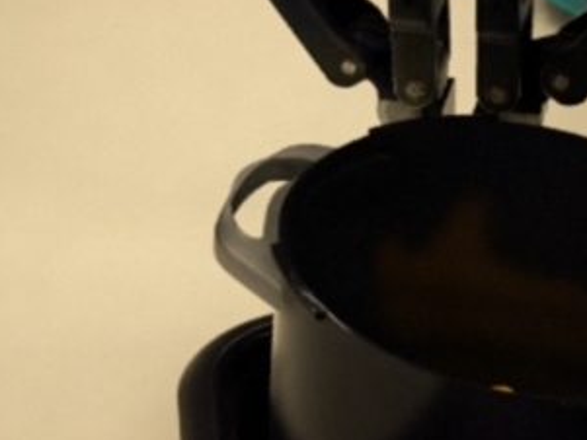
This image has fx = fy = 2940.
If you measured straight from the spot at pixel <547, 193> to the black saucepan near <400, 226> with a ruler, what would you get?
3.9 cm
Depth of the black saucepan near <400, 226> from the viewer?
76.2 cm
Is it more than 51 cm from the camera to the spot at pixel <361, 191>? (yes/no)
Yes
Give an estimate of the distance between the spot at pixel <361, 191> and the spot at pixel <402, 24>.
7.0 cm
